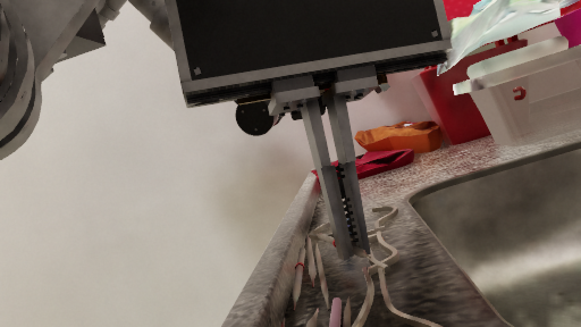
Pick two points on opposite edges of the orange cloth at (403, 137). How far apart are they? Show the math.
Physical size ≈ 15.2 cm
Endpoints: (356, 140), (442, 136)
Size in pixels = √((442 - 356)² + (140 - 136)²) = 86 px
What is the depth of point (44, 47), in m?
0.21
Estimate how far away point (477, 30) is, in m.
0.56
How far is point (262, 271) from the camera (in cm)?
30.3
